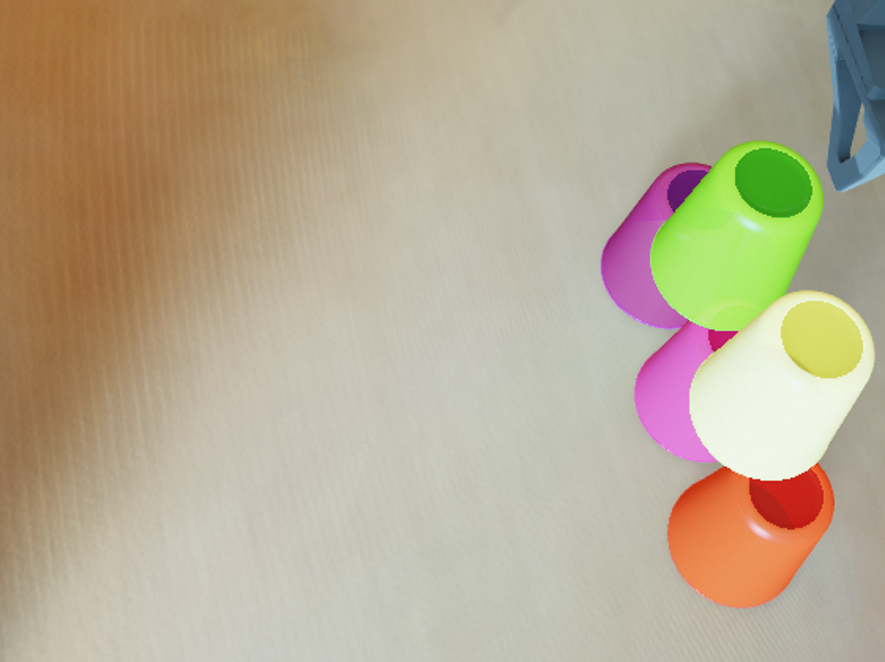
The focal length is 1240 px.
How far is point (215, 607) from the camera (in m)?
0.620
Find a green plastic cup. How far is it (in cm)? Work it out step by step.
Location: (723, 270)
Edges: (678, 311), (807, 162)
Apparent size = sqrt((807 - 678)**2 + (311 - 162)**2) = 197 px
Physical size ~ 10.2 cm
Depth = focal length * physical size / apparent size = 1240 * 10.2 / 197 = 64.2 cm
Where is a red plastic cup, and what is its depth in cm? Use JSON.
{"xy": [718, 531], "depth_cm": 63.0}
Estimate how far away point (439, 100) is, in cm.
77.8
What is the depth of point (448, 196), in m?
0.750
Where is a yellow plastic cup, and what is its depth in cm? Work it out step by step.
Location: (751, 385)
Edges: (735, 335), (834, 434)
Apparent size = sqrt((834 - 735)**2 + (434 - 335)**2) = 140 px
Physical size ~ 6.7 cm
Depth = focal length * physical size / apparent size = 1240 * 6.7 / 140 = 59.3 cm
